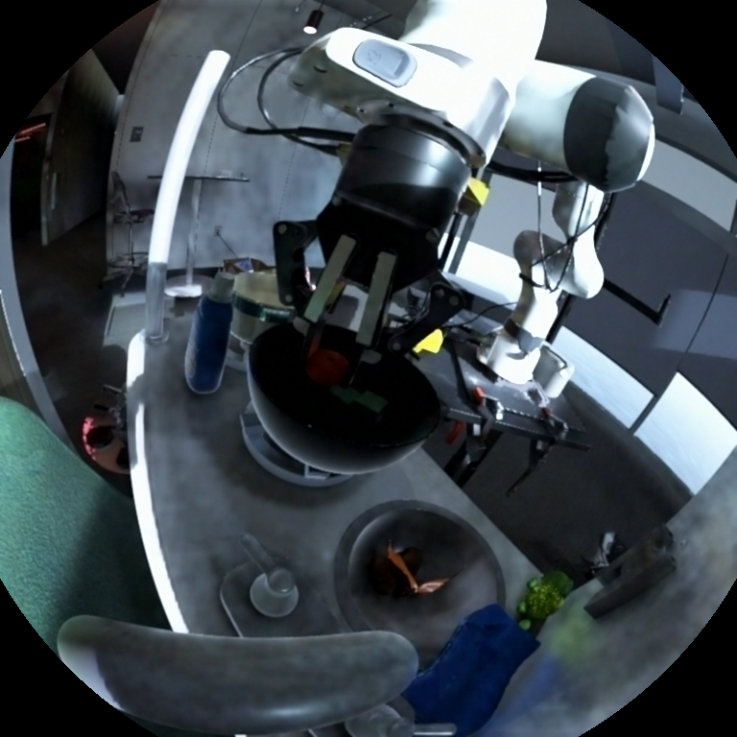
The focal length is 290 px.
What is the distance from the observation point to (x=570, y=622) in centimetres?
13.5

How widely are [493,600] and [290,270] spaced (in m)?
0.320

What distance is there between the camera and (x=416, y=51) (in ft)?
0.247

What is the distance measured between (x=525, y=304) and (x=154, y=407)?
0.767m

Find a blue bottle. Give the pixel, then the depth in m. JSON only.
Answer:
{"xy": [202, 366], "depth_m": 0.249}

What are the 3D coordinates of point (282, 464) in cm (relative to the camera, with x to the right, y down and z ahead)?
(-7.3, 8.2, 23.3)

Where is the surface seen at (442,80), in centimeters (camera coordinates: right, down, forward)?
(3.5, -13.7, 8.7)

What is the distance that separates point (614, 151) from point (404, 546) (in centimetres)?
38.4

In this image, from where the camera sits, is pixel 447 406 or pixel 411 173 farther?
pixel 447 406

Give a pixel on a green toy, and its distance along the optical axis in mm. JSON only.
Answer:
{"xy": [541, 594], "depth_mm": 171}

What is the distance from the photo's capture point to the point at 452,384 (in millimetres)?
710

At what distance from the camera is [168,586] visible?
11.8 centimetres

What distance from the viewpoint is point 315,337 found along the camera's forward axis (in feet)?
0.676

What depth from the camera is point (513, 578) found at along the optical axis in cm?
21.0

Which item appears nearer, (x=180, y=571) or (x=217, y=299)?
(x=180, y=571)

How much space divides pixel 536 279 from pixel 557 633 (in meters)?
0.702

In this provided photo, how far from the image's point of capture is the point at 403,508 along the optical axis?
252 mm

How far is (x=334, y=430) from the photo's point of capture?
0.869ft

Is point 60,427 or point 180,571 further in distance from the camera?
point 60,427
